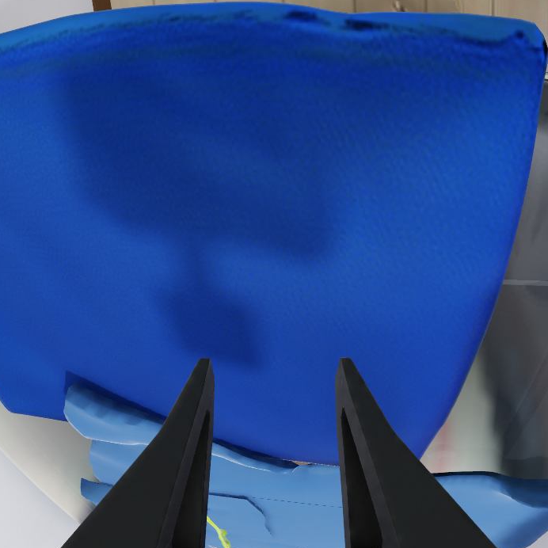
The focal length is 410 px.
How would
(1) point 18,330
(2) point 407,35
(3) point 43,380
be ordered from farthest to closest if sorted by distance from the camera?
(3) point 43,380, (1) point 18,330, (2) point 407,35

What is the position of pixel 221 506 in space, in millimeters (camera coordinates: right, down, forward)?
(-61, 274, 422)

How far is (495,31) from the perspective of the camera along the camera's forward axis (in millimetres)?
104

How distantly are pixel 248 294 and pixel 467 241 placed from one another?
3.95 inches

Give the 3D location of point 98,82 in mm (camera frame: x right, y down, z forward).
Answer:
(-70, -76, 140)

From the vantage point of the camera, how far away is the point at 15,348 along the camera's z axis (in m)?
0.28

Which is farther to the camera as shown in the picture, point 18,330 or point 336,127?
point 18,330

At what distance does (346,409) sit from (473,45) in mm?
123

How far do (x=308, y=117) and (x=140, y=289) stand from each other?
12.3cm

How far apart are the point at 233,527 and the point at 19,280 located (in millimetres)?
425

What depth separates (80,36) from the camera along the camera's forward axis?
0.419 ft

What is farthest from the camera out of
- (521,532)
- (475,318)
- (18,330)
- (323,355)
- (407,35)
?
(521,532)

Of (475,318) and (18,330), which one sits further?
(18,330)

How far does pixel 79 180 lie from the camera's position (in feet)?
0.56

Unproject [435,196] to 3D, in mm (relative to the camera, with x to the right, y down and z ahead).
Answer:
(61, -29, 144)

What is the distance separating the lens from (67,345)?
0.849ft

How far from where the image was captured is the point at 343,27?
117 millimetres

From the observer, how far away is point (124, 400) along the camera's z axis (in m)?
0.28

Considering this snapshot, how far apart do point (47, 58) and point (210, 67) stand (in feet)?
0.24

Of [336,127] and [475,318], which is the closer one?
[336,127]

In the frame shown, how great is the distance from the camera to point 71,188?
0.17m

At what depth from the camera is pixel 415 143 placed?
0.14 m

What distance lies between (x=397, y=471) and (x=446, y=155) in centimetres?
10.9
